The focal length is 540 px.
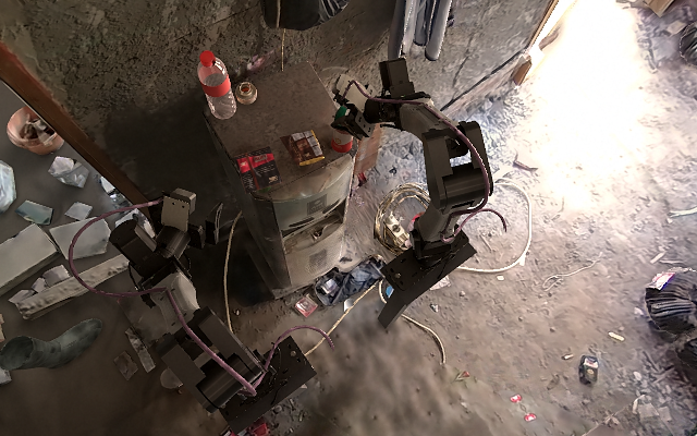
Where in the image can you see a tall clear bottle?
[219, 101]

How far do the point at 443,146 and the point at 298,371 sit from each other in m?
0.608

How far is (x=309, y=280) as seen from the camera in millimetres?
2279

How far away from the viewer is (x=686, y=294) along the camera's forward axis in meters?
2.200

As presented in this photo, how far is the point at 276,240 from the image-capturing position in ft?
5.338

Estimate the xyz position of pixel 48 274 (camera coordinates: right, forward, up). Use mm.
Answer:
(-1310, 2340, -245)

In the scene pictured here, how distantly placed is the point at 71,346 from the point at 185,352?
5.736ft

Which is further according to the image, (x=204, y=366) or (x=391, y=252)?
(x=391, y=252)

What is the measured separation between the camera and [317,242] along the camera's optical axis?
1.777m

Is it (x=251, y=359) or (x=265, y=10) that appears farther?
(x=265, y=10)

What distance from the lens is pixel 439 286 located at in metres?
2.367

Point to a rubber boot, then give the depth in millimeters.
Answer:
[20,352], 2058 millimeters

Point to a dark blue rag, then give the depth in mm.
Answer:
[356,281], 2321 mm

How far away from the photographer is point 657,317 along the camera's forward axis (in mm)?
2257

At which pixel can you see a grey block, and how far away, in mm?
(23,245), 2336 mm

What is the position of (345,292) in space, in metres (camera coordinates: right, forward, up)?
(-0.012, 2.315, -0.322)

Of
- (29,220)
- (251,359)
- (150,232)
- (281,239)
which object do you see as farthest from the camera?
(29,220)

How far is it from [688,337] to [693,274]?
0.863 ft

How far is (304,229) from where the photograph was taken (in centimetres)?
176.7

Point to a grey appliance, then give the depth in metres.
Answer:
(301, 243), 1.773 metres

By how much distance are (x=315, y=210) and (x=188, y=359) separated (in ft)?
2.478

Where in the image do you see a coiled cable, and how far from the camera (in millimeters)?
(379, 216), 2392 millimeters

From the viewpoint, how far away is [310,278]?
2.248 meters
